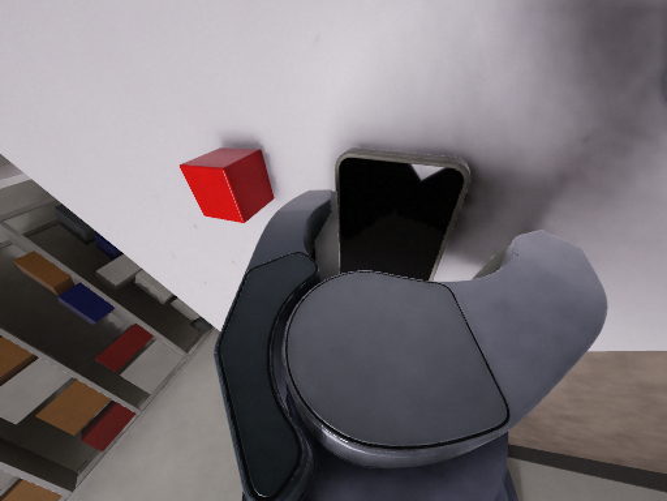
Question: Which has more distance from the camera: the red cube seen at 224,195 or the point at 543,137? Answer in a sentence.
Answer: Of the point at 543,137 and the red cube seen at 224,195, the one with the larger depth is the red cube seen at 224,195.

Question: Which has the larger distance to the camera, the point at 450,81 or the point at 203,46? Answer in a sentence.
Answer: In this photo, of the point at 450,81 and the point at 203,46, the more distant one is the point at 203,46.

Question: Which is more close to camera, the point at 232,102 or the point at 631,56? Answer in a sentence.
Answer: In the comparison between the point at 232,102 and the point at 631,56, the closer to the camera is the point at 631,56.

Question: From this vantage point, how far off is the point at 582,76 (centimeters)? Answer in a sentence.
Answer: In this image, the depth of the point at 582,76 is roughly 9 cm.

